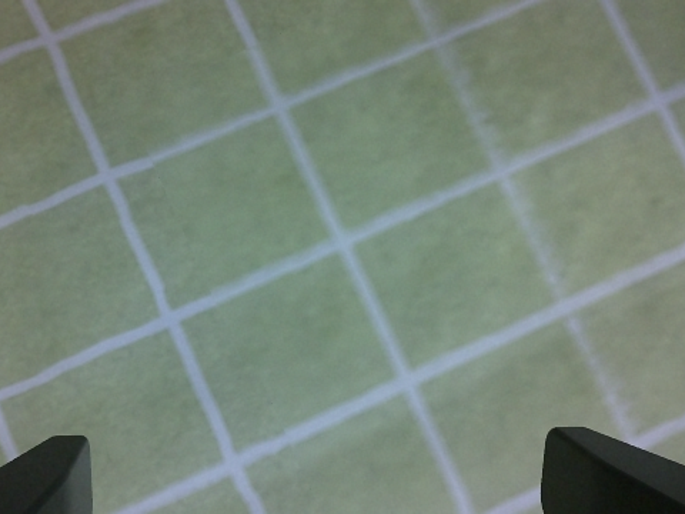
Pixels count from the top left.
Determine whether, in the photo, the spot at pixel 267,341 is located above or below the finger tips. above
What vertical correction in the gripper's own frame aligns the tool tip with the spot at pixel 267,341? down 2.7 cm
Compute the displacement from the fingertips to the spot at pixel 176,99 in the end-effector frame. left 2.2 cm, up 3.1 cm, forward 13.9 cm
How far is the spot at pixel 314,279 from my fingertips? around 12.3 cm
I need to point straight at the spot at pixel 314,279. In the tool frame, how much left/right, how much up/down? right 1.2 cm, down 1.2 cm
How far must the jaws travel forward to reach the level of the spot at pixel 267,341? around 11.5 cm
